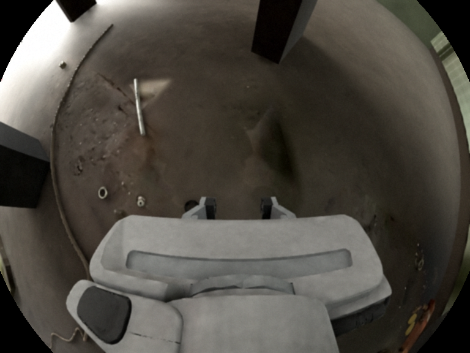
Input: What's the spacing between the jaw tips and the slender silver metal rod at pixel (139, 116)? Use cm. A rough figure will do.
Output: ~25 cm
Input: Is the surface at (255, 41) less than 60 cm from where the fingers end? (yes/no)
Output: Yes
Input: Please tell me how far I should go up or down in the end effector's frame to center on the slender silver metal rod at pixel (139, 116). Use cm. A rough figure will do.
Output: Up 8 cm
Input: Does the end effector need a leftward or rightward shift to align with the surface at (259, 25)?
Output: Right
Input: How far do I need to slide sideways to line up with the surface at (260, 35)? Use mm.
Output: Right 47 mm
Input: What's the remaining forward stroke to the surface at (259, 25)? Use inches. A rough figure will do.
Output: ~8 in
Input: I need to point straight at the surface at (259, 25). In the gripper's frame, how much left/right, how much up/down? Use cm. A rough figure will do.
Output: Right 4 cm, up 26 cm
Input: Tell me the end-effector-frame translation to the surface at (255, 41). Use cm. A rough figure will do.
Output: Right 4 cm, up 23 cm, forward 23 cm
